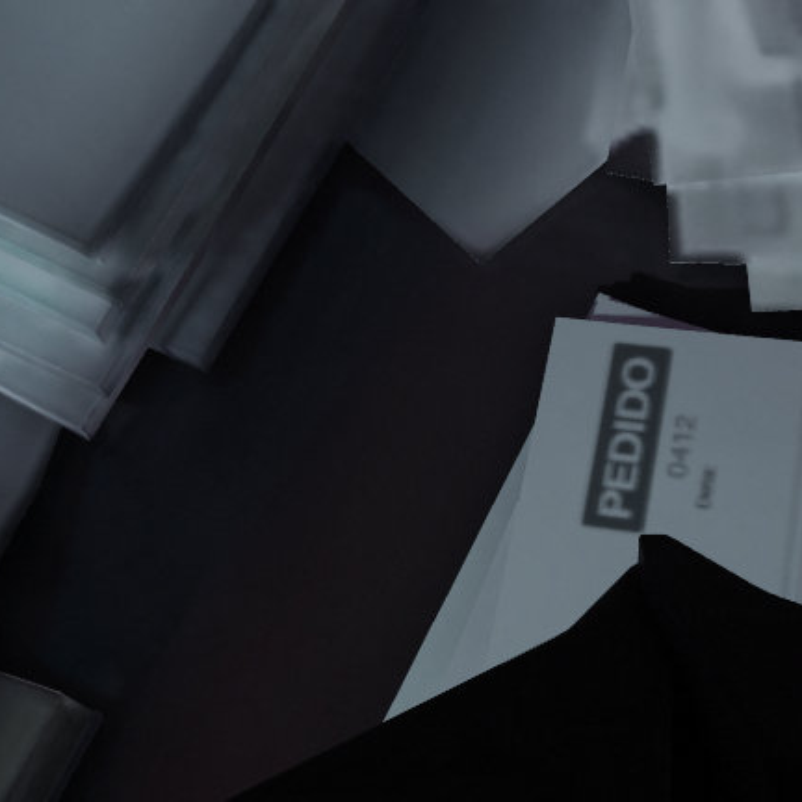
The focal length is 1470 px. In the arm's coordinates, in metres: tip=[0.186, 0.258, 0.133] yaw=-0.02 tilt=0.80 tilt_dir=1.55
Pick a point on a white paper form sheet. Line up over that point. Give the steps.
White paper form sheet: pixel (476, 650)
Going straight down, the gripper lands at: (631, 784)
Error right in the image ~ -0.026 m
Error up in the image ~ 0.022 m
Image right, in the arm's axes = (cos(yaw), sin(yaw)) = (cos(-0.02), sin(-0.02)) = (1.000, -0.020)
Image up, in the arm's axes = (-sin(yaw), cos(yaw)) = (0.020, 1.000)
Move = error right * image right + error up * image up = -0.026 * (1.000, -0.020) + 0.022 * (0.020, 1.000) = (-0.026, 0.023) m
Target = tip + move = (0.186, 0.258) + (-0.026, 0.023) = (0.160, 0.281) m
Distance to move = sqrt((-0.026)**2 + 0.023**2) = 0.035 m
Lined up already (within 0.02 m)? 0.035 >= 0.02, so no
